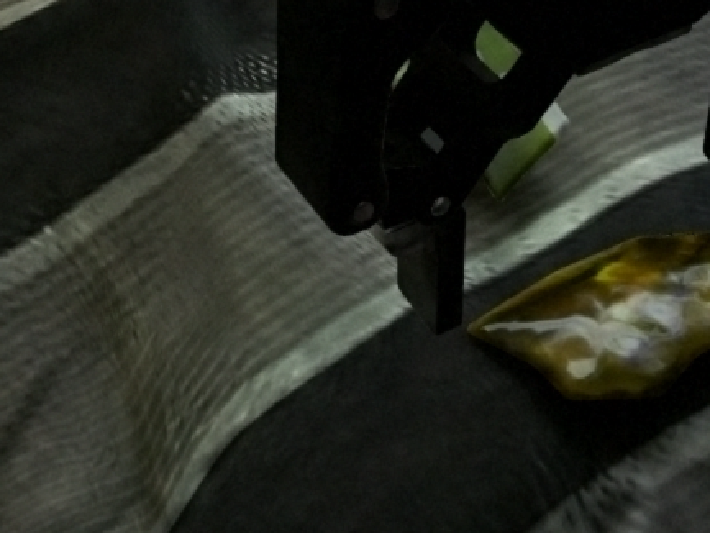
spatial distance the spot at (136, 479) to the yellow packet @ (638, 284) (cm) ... 15
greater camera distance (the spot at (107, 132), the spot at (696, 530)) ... spot at (107, 132)
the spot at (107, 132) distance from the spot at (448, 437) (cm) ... 15
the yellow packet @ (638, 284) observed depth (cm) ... 38
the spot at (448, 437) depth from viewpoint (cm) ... 35
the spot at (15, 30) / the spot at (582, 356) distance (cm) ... 20
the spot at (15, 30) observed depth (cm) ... 44
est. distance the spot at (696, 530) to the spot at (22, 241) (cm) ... 21
